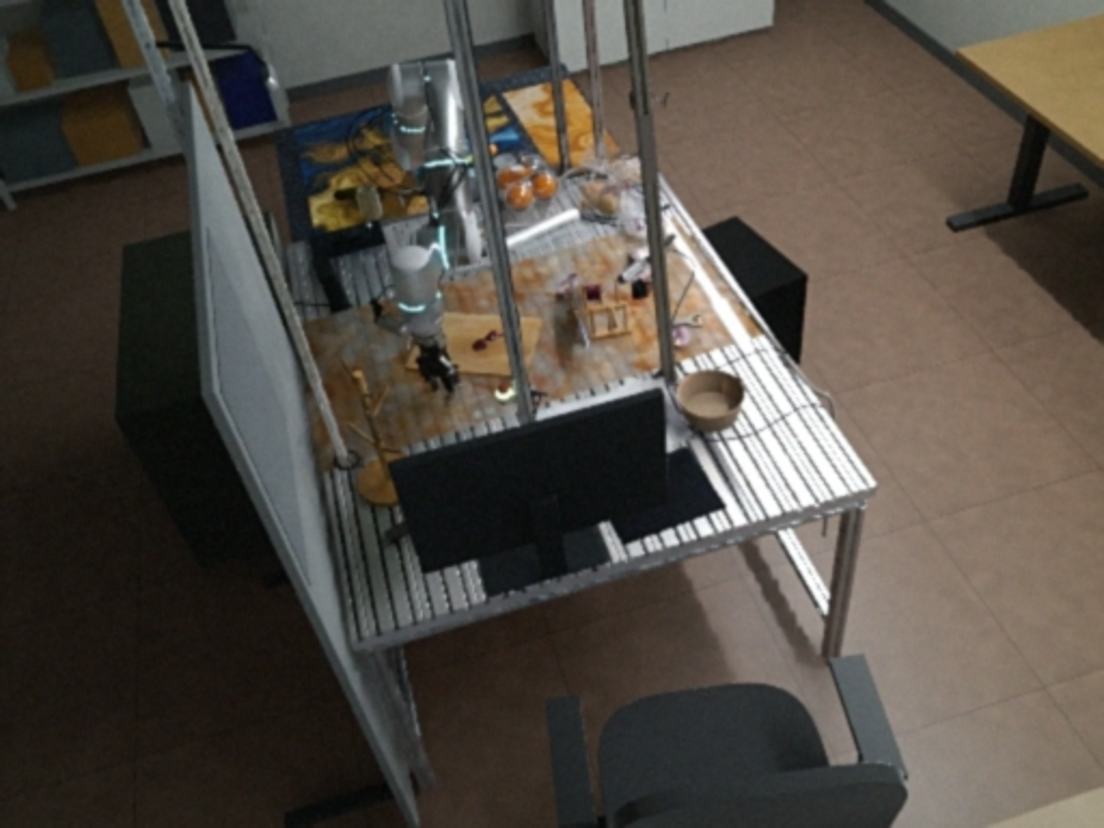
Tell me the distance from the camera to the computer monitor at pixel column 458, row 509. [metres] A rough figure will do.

Roughly 2.0 meters from the viewpoint.

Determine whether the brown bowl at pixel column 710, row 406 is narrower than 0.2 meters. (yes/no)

Yes.

